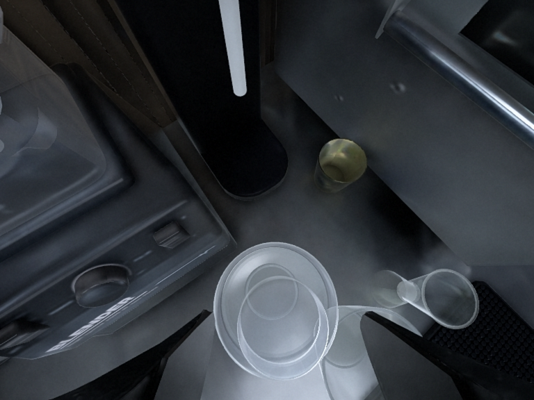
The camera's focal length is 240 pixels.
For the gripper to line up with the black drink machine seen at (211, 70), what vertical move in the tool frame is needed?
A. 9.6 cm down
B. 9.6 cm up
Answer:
B
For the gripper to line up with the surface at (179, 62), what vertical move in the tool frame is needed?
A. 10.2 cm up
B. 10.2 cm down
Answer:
A
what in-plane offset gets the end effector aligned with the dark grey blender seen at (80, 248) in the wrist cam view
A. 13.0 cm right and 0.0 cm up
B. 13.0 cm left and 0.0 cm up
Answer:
B
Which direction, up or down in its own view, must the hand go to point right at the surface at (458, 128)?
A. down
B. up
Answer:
B
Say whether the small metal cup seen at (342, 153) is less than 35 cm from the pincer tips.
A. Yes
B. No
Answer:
A
